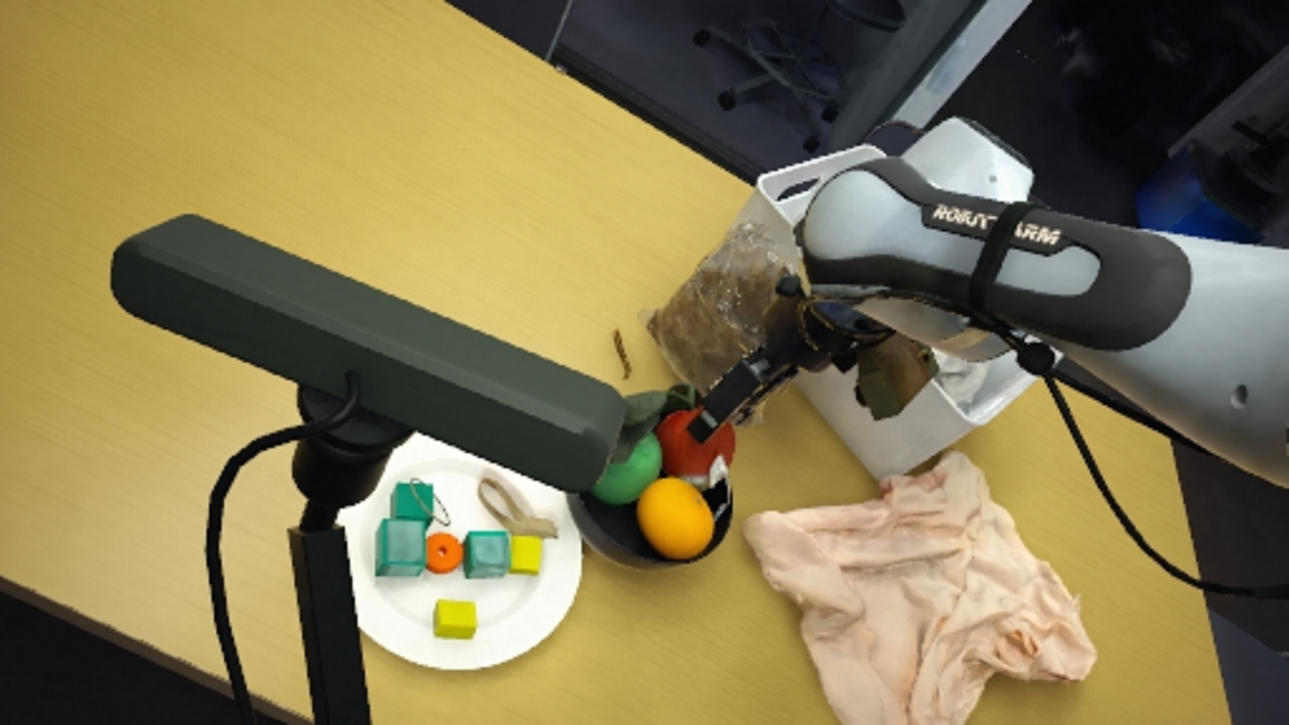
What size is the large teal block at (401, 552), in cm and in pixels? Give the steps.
Physical span ~ 4.7 cm
Edge pixels: (401, 518), (401, 576)
Span in the image = 576 - 518 = 58 px
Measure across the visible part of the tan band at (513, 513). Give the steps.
Physical span ~ 7.9 cm
Edge pixels: (478, 489), (549, 538)
Span in the image = sqrt((549 - 478)**2 + (538 - 489)**2) = 86 px
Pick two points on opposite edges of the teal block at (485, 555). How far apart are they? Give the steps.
Physical span ~ 4.0 cm
Edge pixels: (463, 555), (511, 555)
Span in the image = 511 - 463 = 48 px
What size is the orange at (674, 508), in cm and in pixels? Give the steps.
Physical span ~ 7.2 cm
Edge pixels: (674, 478), (674, 558)
Span in the image = 558 - 478 = 80 px
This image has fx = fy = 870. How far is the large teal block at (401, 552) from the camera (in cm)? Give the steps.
Distance = focal length * physical span / span in the image = 870 * 4.7 / 58 = 70.5 cm
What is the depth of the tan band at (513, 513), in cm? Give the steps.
Distance = focal length * physical span / span in the image = 870 * 7.9 / 86 = 79.9 cm
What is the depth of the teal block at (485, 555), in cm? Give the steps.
Distance = focal length * physical span / span in the image = 870 * 4.0 / 48 = 72.5 cm
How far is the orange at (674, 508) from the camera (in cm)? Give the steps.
Distance = focal length * physical span / span in the image = 870 * 7.2 / 80 = 78.3 cm
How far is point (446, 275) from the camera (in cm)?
94.2
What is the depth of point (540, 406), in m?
0.279
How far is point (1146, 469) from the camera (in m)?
1.329
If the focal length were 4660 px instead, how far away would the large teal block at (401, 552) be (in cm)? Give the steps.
Distance = focal length * physical span / span in the image = 4660 * 4.7 / 58 = 377.6 cm
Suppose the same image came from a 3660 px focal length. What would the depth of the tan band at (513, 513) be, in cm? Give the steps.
Distance = focal length * physical span / span in the image = 3660 * 7.9 / 86 = 336.2 cm
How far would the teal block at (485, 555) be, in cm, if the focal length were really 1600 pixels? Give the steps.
Distance = focal length * physical span / span in the image = 1600 * 4.0 / 48 = 133.3 cm
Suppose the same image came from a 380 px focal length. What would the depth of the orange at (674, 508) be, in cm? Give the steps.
Distance = focal length * physical span / span in the image = 380 * 7.2 / 80 = 34.2 cm
